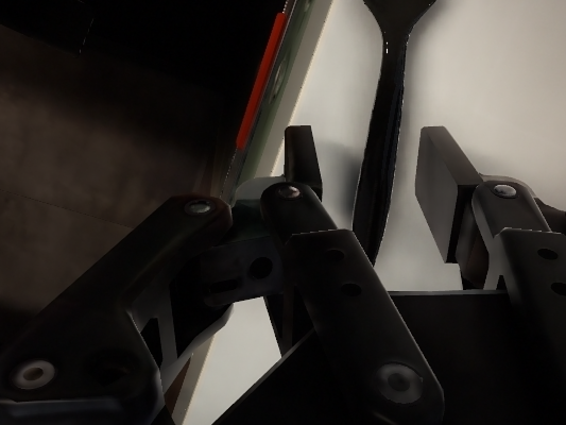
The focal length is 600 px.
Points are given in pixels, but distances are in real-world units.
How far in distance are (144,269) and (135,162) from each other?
98.3 centimetres

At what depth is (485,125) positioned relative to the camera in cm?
19.0

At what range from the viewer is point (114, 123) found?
1.02m

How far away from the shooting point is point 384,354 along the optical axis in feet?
0.25

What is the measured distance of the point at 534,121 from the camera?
191mm

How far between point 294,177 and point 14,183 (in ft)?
3.35

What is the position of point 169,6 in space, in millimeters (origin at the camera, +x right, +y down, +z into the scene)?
(-182, -328, 966)

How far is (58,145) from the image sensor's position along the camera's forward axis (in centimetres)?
102.8

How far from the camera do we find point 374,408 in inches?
2.77

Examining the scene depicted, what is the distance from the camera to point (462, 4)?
17.7 cm

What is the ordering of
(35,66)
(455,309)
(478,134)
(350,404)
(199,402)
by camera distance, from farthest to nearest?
(35,66), (199,402), (478,134), (455,309), (350,404)

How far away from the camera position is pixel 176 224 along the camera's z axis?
0.368 feet

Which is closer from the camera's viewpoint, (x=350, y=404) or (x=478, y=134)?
(x=350, y=404)

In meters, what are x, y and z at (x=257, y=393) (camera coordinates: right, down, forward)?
(-0.003, 0.024, 0.081)

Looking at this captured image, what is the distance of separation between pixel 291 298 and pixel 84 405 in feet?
0.13

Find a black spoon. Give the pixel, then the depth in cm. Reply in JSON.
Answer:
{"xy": [366, 205], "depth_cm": 18.8}

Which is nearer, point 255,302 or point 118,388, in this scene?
point 118,388

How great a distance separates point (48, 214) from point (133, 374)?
1.06m
